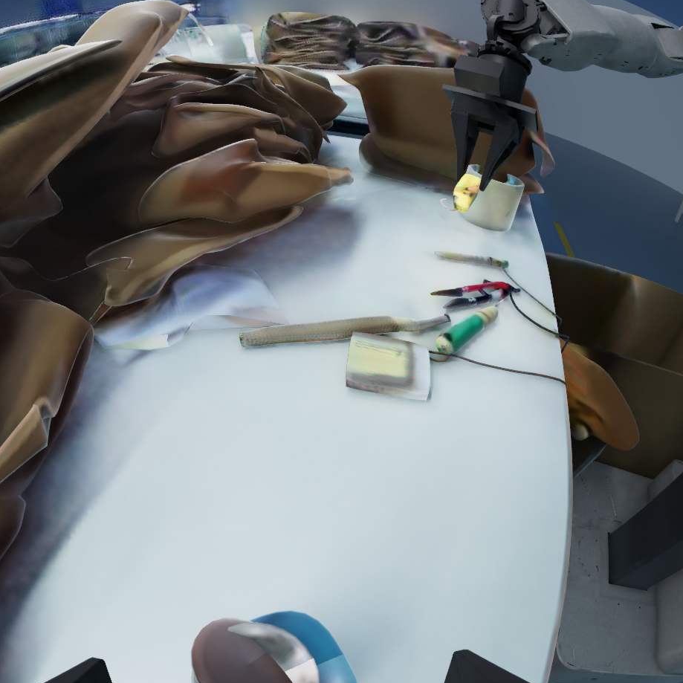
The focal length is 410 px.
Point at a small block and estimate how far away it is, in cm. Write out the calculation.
Position in the image: (384, 356)
Edges: (347, 359), (430, 372)
Span in the image = sqrt((430 - 347)^2 + (372 - 359)^2) = 84 px
Real span ≈ 6.9 cm
Depth = focal length * real span / span in the image = 410 * 6.9 / 84 = 33.7 cm
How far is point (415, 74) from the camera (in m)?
0.496
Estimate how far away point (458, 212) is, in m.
0.566
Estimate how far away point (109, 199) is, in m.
0.361
